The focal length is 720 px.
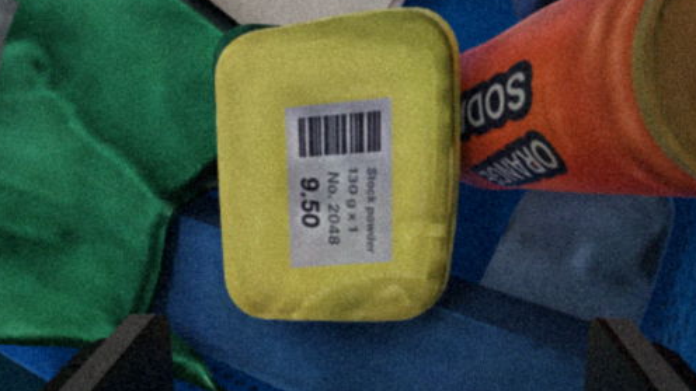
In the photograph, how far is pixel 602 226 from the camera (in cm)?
23.8

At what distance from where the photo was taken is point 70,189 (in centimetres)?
29.0

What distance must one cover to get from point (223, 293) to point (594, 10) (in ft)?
0.582

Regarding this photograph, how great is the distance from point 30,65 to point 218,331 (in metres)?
0.140

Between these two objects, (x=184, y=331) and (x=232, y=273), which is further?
(x=184, y=331)

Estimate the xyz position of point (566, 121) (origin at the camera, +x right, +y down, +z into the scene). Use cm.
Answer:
(4.9, -1.7, 16.0)

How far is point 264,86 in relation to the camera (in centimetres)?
21.7

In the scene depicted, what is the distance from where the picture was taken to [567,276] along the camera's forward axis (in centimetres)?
24.6

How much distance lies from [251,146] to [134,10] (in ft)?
0.387

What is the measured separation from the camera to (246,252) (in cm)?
23.3

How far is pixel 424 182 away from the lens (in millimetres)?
213

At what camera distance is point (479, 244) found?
28.8 cm

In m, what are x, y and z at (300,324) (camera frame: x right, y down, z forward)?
(-0.017, 0.046, 0.259)

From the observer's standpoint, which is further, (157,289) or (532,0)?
(157,289)

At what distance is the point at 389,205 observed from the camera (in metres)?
0.217

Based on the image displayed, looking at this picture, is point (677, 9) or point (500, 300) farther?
point (500, 300)

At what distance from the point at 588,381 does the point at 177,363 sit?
6.70 inches

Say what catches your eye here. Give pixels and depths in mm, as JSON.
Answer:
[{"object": "yellow box", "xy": [369, 173], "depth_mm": 216}, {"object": "orange can", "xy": [691, 108], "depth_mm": 135}, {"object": "green cloth", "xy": [72, 229], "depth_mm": 296}]
